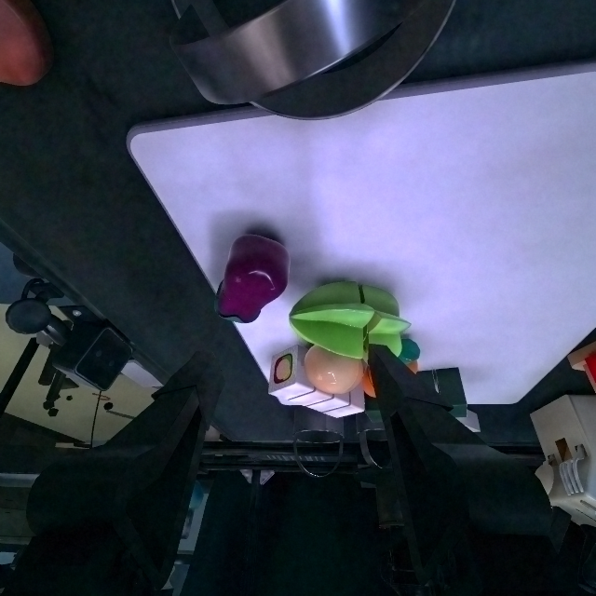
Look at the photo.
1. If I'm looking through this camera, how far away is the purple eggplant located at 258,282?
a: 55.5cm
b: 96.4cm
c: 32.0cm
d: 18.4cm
d
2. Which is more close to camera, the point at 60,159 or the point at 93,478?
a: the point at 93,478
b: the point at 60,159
a
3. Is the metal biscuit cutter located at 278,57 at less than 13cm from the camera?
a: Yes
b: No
a
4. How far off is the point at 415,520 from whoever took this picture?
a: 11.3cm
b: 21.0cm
a
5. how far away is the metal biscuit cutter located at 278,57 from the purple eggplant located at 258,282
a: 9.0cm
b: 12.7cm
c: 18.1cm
b
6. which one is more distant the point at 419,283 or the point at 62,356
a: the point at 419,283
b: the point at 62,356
b
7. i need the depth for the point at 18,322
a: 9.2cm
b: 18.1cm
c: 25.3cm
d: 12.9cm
c
